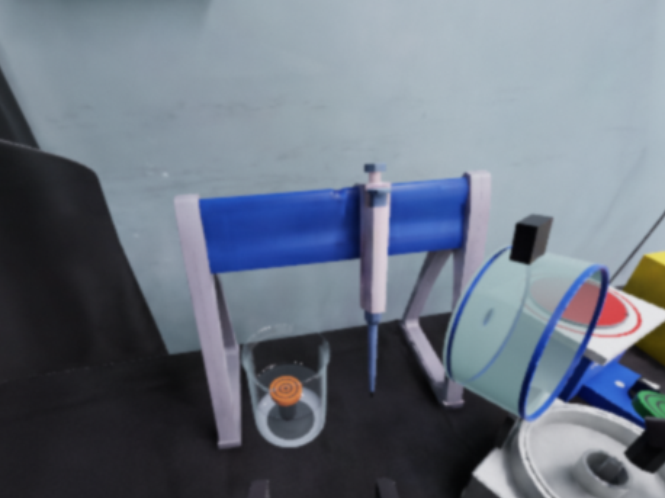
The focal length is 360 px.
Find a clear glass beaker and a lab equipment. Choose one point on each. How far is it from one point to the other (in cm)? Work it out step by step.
Clear glass beaker: at (292, 373), depth ≈ 44.0 cm
Lab equipment: at (519, 362), depth ≈ 26.5 cm
Offset in the image plane ≈ 17.5 cm
Depth offset = 44.0 − 26.5 = 17.5 cm
Total distance = √(offset in the image plane² + depth offset²) = √(17.5² + 17.5²) = 24.7 cm
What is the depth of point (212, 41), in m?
0.562
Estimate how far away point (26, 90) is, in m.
0.551
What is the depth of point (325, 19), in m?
0.575
